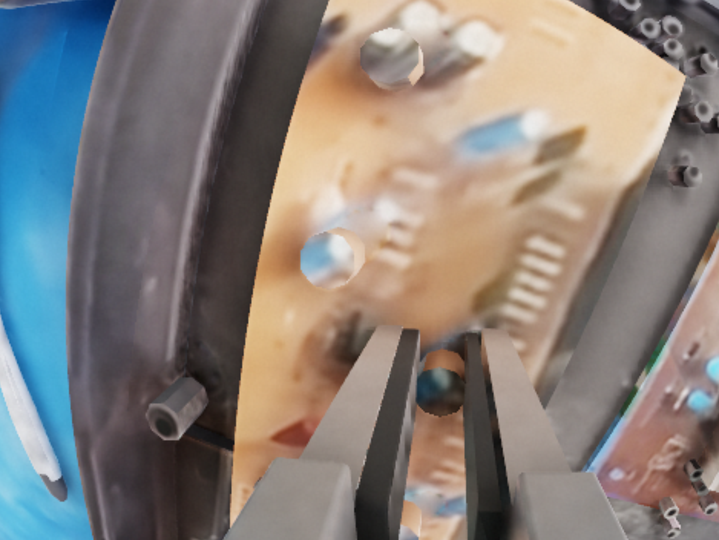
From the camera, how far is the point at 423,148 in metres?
0.071

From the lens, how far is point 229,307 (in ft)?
0.355

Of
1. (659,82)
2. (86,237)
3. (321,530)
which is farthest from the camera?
(86,237)

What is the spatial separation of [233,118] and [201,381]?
0.066m

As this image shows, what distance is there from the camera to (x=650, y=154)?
0.064 metres

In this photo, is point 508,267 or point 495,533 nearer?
point 495,533

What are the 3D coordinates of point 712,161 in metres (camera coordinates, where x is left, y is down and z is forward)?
(-0.076, -0.027, 0.079)

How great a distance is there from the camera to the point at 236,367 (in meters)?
0.112

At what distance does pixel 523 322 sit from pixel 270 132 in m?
0.066

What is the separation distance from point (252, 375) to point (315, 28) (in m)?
0.073

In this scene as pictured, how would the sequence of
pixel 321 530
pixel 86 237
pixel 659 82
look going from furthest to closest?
pixel 86 237
pixel 659 82
pixel 321 530

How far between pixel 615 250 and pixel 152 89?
9.0cm

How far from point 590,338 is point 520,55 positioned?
63 millimetres

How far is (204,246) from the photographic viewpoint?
0.106 meters

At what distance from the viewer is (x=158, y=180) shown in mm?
88

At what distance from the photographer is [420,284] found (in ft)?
0.249

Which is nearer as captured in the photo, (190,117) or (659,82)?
(659,82)

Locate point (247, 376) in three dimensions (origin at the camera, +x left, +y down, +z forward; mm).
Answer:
(22, 20, 87)

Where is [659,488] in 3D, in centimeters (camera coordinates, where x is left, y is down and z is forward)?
(-8.0, 5.8, 9.4)

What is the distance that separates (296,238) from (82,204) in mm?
47

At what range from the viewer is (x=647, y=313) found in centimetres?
8.9

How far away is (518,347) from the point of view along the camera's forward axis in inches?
2.96
